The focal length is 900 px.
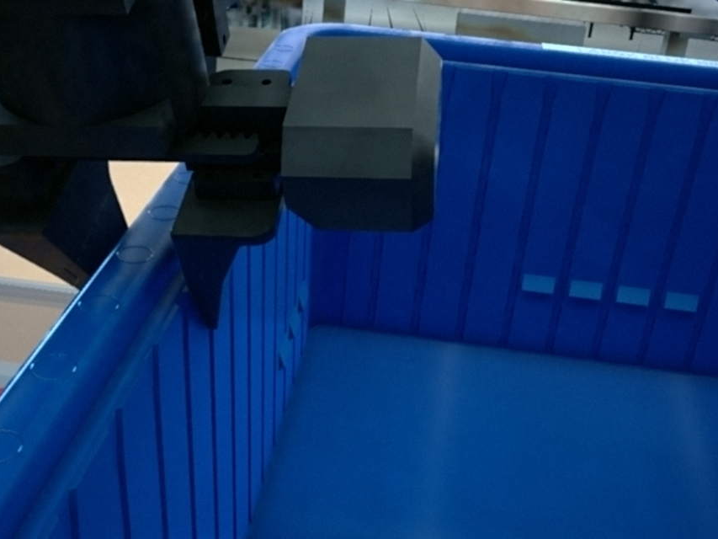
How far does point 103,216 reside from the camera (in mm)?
289

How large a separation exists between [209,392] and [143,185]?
789 millimetres

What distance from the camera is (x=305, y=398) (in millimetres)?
546

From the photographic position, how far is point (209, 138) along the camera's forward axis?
249mm

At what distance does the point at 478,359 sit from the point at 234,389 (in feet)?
0.853

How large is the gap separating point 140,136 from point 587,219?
0.388 m

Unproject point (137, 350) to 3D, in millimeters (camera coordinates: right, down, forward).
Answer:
(-62, 23, 251)

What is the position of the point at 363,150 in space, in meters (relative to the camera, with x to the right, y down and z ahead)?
(0.001, -0.030, 0.227)

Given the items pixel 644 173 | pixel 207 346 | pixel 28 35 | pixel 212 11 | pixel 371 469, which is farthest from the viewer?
pixel 644 173

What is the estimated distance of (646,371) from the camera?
60.2 centimetres

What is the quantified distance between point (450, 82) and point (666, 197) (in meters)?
0.149

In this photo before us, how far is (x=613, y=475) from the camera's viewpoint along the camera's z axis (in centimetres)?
50.8

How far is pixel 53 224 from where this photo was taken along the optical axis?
26.0 centimetres

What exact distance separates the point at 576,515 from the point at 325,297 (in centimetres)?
22.1

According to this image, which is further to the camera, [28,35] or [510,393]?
[510,393]

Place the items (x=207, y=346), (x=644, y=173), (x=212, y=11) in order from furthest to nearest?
1. (x=644, y=173)
2. (x=207, y=346)
3. (x=212, y=11)

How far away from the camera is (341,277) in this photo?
60.1 cm

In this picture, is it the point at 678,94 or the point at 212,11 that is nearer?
the point at 212,11

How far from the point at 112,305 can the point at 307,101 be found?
0.078 meters

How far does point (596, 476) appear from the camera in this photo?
1.660 ft

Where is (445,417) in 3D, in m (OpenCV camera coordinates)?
(0.052, 0.089, 0.541)

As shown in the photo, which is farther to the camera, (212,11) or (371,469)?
(371,469)

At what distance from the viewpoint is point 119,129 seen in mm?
227
